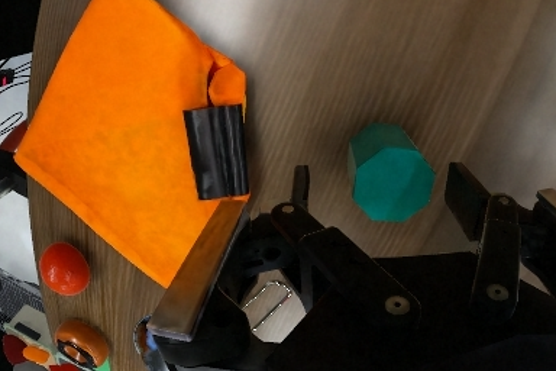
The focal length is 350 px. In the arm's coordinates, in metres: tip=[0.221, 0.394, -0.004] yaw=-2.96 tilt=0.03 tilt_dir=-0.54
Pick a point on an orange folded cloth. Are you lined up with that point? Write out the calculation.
Orange folded cloth: pixel (152, 177)
Spot straight below the gripper: (371, 155)
Gap right in the image ≈ -0.122 m
Gap up in the image ≈ -0.001 m
Image right, in the arm's axes = (cos(yaw), sin(yaw)) = (cos(-2.96), sin(-2.96)) = (-0.984, -0.181)
Image up, in the arm's axes = (-sin(yaw), cos(yaw)) = (0.181, -0.984)
Move = gap right × image right + gap up × image up = -0.122 × (-0.984, -0.181) + (-0.001) × (0.181, -0.984) = (0.120, 0.023) m
Goal = tip + move = (0.221, 0.394) + (0.120, 0.023) = (0.341, 0.417) m
Distance to move = √(0.120² + 0.023²) = 0.122 m
Lined up (within 0.02 m)? 0.122 ≥ 0.02, so no
